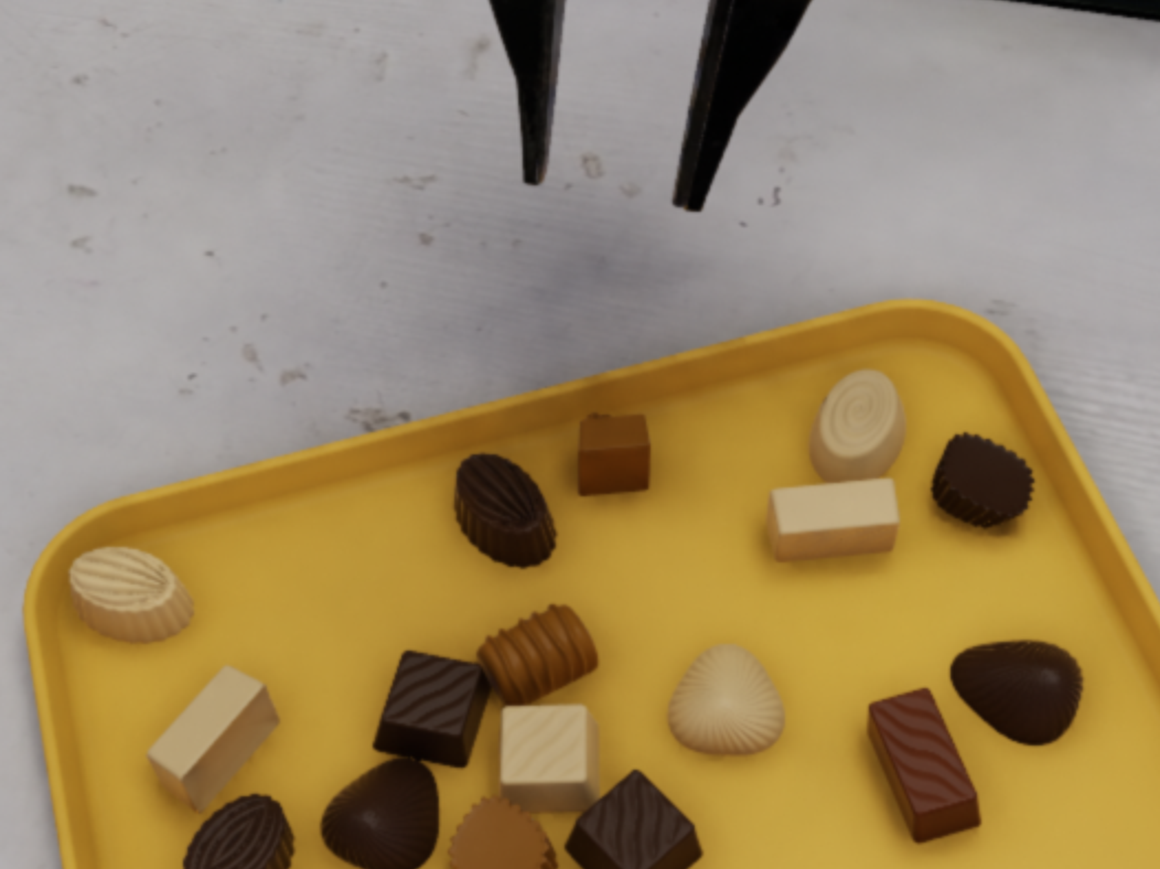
what depth is the dark pointed chocolate at pixel (1048, 691) at
Maybe 58.4 centimeters.
Give me the range from the camera to the dark square chocolate at pixel (428, 717).
Looks like 59.4 centimeters.
What's the span of the white rectangular chocolate at pixel (217, 711) along its longest direction?
Roughly 3.9 centimeters.
